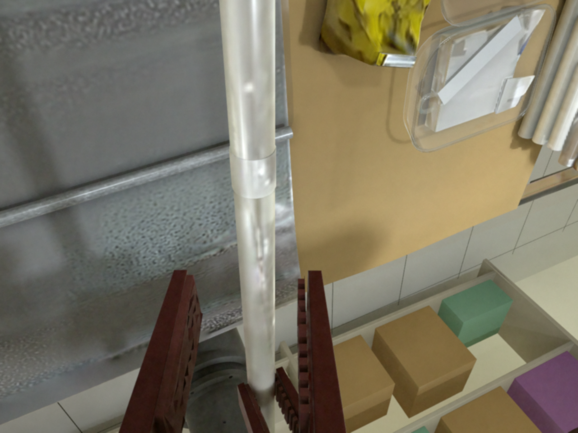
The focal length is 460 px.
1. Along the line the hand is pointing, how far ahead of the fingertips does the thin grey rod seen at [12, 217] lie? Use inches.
about 5.0 inches
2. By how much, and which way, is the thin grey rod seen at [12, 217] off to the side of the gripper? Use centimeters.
15.9 centimeters to the left
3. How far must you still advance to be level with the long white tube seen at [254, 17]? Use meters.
about 0.034 meters
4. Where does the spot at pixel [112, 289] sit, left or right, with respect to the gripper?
left
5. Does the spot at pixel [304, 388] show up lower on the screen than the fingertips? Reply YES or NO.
YES
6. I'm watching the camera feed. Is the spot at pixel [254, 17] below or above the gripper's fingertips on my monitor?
above
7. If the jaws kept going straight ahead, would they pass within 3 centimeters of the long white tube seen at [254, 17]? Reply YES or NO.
NO
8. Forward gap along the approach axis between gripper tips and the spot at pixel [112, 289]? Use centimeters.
about 15.1 centimeters
